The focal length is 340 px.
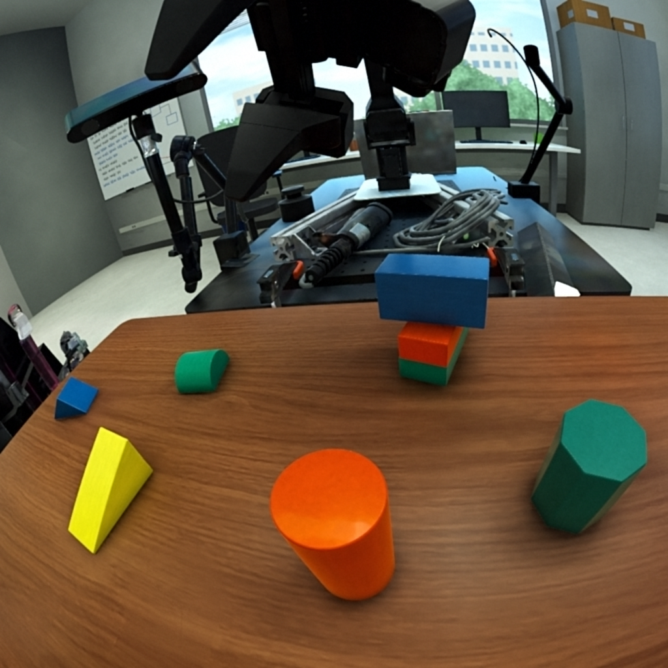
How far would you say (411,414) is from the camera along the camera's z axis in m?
0.168

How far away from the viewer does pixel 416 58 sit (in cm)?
12.2

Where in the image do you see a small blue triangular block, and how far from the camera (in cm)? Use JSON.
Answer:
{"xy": [74, 398], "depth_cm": 21.0}

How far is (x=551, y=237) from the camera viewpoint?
0.432 meters

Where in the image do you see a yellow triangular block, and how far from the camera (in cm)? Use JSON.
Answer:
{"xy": [111, 457], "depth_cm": 14.0}

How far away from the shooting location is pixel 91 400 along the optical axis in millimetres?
221

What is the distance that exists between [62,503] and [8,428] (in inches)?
52.48

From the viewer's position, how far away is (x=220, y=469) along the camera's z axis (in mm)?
157

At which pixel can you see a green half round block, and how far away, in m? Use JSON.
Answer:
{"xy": [195, 376], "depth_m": 0.209}

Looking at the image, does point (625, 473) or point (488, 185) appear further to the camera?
point (488, 185)

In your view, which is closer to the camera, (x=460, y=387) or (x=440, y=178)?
(x=460, y=387)

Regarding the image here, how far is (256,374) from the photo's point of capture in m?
0.220

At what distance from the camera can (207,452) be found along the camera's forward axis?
0.168 meters

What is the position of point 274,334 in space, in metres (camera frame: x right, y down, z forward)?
(-0.046, 0.001, 0.257)

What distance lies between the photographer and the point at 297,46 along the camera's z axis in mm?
126

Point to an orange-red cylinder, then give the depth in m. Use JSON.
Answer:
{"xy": [343, 493], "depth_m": 0.074}

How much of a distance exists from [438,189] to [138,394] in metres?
0.559

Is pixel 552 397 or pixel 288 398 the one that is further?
pixel 288 398

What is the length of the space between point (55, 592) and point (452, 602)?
0.185 meters

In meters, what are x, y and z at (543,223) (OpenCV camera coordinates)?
(0.370, -0.195, 0.498)

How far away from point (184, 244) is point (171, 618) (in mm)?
421
